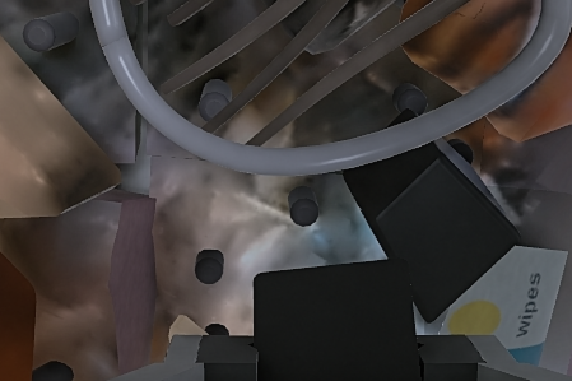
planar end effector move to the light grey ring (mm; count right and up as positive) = [26, 45]
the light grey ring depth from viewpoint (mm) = 161
